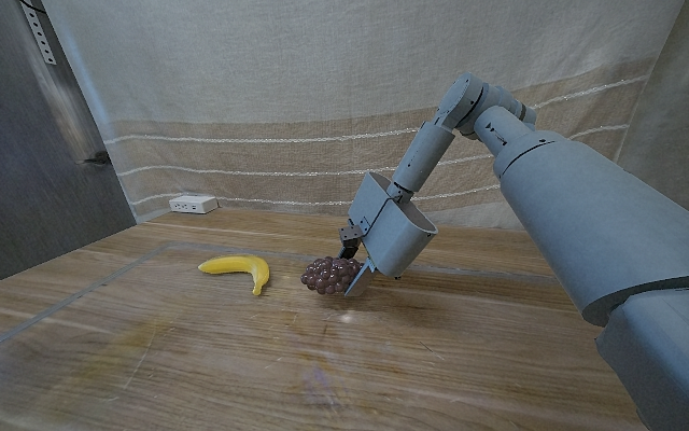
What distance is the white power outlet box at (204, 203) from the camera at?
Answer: 75.5 centimetres
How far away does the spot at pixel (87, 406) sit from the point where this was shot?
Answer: 24.6 centimetres
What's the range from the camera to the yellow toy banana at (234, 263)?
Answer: 45.2 centimetres
